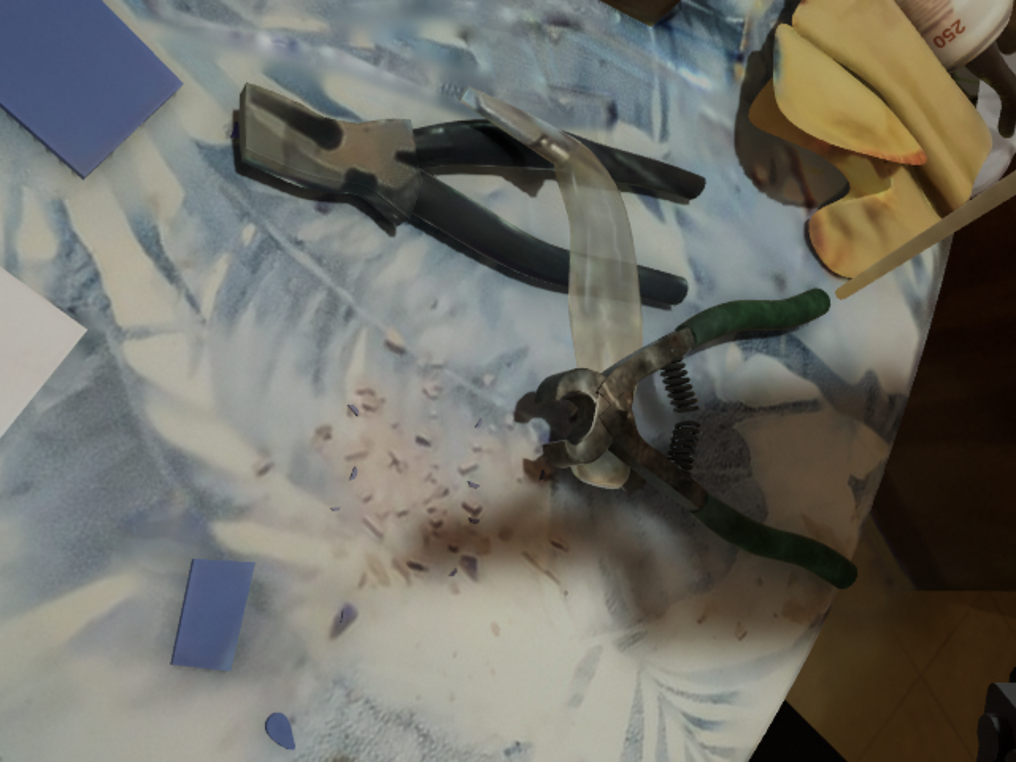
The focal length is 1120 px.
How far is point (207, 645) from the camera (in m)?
0.362
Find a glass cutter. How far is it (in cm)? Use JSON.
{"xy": [613, 330], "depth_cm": 43.8}
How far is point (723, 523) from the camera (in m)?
0.445
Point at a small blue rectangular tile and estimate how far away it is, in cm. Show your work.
Pixel: (218, 589)
Edge pixels: (200, 668), (223, 560)
Apparent size = √((223 - 200)² + (668 - 560)²) = 110 px
Physical size ≈ 3.5 cm
Distance from the camera = focal length × physical size / apparent size = 1120 × 3.5 / 110 = 35.6 cm
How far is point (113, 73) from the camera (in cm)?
38.3
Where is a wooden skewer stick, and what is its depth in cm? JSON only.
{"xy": [889, 262], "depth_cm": 24.8}
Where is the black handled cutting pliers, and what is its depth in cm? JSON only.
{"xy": [354, 156], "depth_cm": 40.5}
